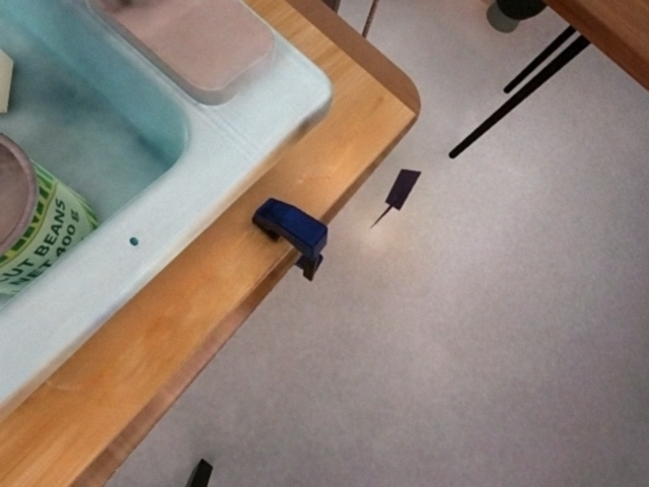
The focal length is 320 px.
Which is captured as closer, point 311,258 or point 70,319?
point 70,319

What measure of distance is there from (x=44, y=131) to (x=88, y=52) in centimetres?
5.6

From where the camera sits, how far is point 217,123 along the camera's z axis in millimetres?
152

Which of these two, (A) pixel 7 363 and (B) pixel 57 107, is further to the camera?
(B) pixel 57 107

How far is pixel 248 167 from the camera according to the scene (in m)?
0.150

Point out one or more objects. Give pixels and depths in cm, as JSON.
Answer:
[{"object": "blue clamp", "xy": [294, 232], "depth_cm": 18.9}]

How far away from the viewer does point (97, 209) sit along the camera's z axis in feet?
0.600

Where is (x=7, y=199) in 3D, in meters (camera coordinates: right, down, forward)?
(-0.132, -0.018, 0.133)

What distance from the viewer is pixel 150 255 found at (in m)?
0.132

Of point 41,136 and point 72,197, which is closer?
point 72,197

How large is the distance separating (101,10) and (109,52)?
0.061 feet

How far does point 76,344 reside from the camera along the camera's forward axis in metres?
0.123

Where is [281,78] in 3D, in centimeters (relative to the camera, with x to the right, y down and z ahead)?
(-2.2, -8.5, 16.5)

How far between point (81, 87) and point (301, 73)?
13.9 cm

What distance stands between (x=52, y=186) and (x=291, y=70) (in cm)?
12.5

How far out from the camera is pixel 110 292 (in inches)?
4.93

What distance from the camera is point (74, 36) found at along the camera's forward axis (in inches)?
6.55

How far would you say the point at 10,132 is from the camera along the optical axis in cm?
18.3
